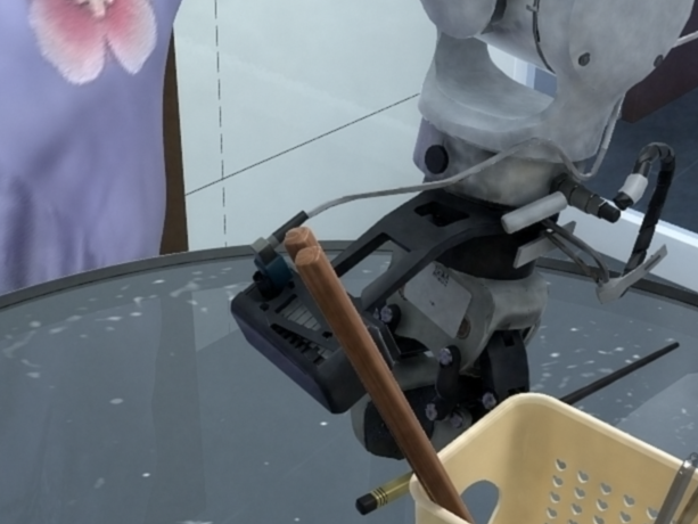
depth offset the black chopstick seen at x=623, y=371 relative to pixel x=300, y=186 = -1319mm
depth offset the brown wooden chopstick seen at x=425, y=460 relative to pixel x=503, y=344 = -187mm
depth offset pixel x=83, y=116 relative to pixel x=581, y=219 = -1177mm
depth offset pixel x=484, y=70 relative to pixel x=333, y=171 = -1507mm
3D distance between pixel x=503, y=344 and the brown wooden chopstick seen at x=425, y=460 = 194mm
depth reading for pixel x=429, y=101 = 520mm
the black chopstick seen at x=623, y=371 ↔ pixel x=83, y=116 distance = 580mm
